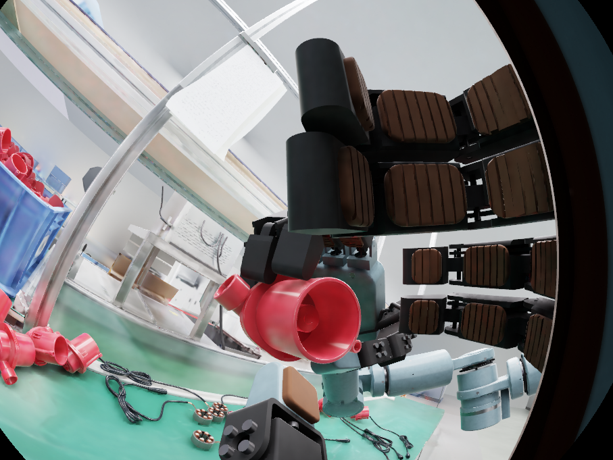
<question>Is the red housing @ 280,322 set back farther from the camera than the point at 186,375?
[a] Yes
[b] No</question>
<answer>b</answer>
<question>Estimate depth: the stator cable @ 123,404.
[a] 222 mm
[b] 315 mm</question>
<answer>a</answer>
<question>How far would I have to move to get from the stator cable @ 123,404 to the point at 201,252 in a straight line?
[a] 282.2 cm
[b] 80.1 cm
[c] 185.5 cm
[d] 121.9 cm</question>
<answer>b</answer>
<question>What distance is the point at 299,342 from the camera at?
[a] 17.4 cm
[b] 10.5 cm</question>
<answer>b</answer>
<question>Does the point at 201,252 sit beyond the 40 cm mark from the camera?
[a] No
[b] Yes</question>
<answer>b</answer>
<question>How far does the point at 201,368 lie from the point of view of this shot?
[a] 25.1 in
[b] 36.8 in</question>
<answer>a</answer>
